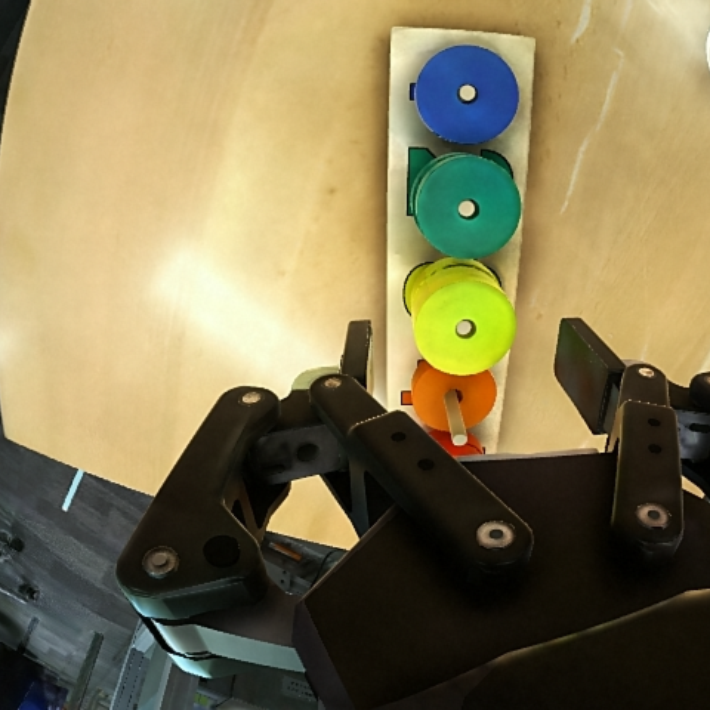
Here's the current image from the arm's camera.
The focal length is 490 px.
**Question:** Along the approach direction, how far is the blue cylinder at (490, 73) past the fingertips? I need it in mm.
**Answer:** 30 millimetres

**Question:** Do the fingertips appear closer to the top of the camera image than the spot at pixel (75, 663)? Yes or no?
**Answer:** yes

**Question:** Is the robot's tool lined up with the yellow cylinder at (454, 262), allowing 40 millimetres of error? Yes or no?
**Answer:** yes

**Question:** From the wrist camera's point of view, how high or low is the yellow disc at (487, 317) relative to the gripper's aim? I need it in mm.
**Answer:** 4 millimetres up

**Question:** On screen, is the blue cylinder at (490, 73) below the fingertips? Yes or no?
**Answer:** no

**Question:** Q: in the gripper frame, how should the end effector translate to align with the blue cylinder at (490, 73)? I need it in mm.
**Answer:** 13 millimetres right, then 88 millimetres up

